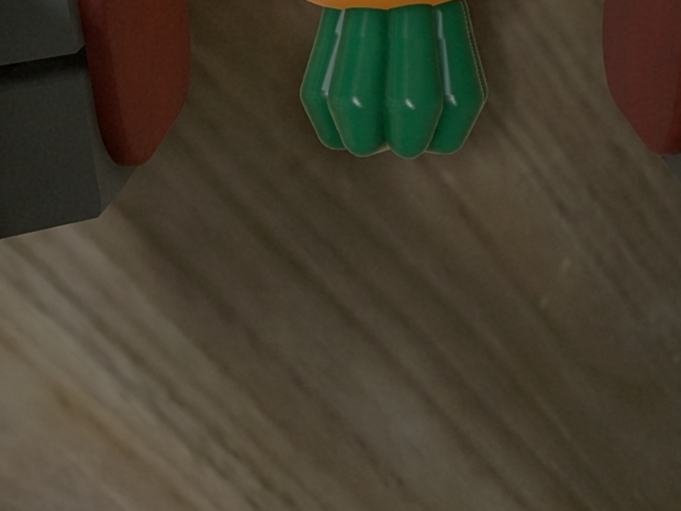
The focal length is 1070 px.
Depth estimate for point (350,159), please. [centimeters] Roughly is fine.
It's about 18 centimeters away.
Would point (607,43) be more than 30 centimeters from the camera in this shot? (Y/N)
N.
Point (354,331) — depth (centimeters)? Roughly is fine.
Its depth is about 19 centimeters.
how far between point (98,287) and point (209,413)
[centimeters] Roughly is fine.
Approximately 3 centimeters.
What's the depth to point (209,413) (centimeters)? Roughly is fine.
Depth: 20 centimeters.
